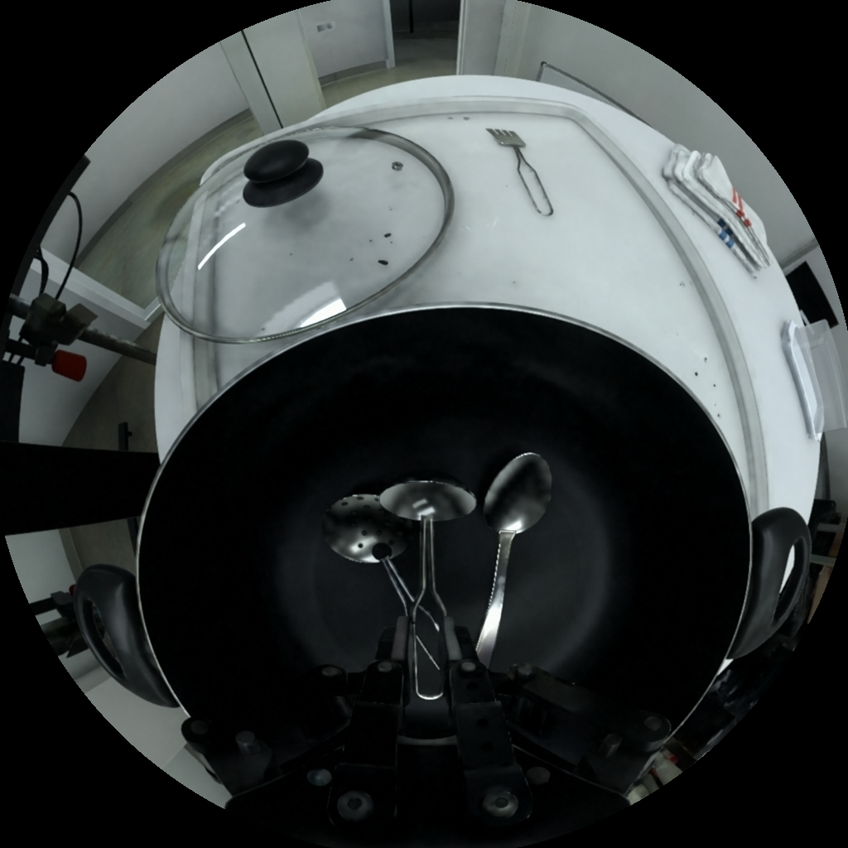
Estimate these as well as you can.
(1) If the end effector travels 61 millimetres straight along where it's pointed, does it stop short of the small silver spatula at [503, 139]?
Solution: No
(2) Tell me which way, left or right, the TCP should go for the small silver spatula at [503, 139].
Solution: Right
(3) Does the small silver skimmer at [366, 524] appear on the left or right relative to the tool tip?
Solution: Left
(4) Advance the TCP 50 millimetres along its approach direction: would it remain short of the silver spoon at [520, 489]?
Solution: No
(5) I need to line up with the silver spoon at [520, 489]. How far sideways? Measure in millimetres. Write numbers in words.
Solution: Right by fifty millimetres
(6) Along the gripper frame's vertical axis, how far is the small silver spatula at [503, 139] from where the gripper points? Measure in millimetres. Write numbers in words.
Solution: Up by three hundred eighty-two millimetres
